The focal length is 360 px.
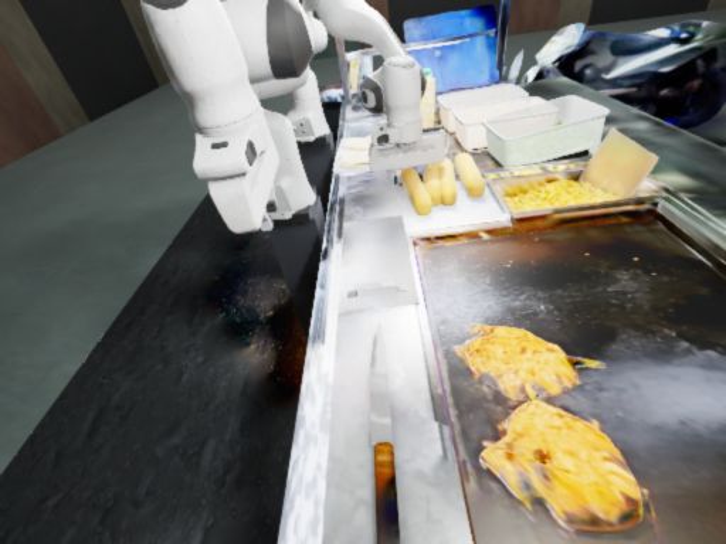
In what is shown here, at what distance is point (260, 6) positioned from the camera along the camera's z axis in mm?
434

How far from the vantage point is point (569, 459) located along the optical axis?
0.410 m

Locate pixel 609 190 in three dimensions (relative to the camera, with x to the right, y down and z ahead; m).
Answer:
(0.594, -0.197, 0.862)

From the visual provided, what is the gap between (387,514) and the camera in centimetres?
37.8

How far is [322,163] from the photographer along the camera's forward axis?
1.512 meters

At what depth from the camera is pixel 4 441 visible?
144.6 cm

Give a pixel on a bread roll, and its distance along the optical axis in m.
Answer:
(407, 179), 0.942 m

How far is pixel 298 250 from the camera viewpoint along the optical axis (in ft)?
3.433

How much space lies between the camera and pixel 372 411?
479 mm

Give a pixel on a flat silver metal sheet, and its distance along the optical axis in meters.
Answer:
(369, 275), 0.709 meters

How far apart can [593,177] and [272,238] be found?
33.90 inches

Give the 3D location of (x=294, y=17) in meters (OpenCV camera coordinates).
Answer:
(-0.085, -0.313, 0.440)

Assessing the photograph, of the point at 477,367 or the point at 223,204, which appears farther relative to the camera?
the point at 477,367

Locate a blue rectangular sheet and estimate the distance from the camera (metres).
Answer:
[455,74], 1.681 metres

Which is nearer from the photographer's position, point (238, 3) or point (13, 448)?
point (238, 3)

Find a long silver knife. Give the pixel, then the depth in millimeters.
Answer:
(379, 401), 489 millimeters

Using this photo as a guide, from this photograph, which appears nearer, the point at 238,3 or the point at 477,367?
the point at 238,3

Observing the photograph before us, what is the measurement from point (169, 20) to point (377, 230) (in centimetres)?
55.3

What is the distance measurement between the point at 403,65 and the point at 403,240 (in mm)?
385

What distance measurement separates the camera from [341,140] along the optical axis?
1321 millimetres

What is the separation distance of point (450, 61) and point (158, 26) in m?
1.627
